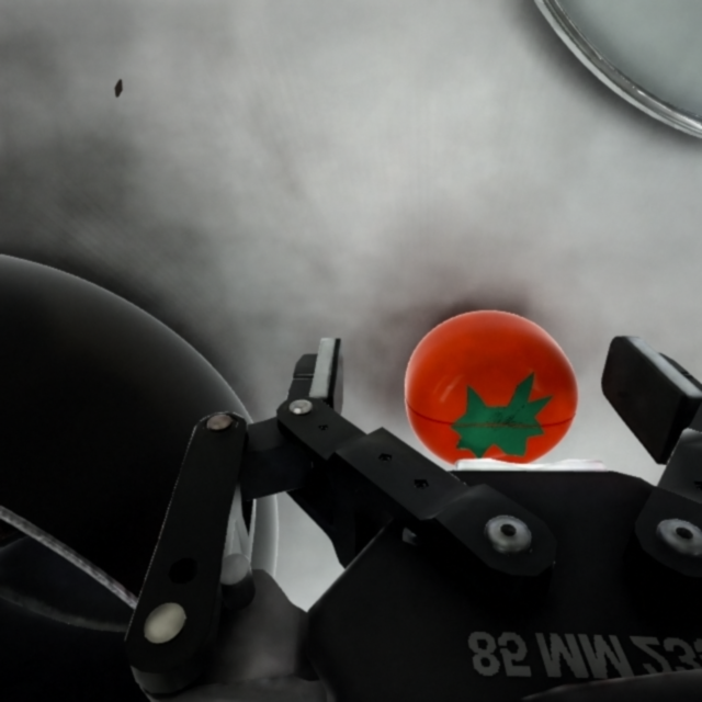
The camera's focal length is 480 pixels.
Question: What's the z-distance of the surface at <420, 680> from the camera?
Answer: 62 mm

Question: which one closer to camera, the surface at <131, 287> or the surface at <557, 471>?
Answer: the surface at <557, 471>

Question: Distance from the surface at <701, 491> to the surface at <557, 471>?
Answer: 23 mm

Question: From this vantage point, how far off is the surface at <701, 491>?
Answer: 82 mm

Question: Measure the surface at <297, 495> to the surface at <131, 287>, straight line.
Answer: 118 mm

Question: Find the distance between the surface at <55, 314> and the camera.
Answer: 146 mm

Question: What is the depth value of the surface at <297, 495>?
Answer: 117 mm

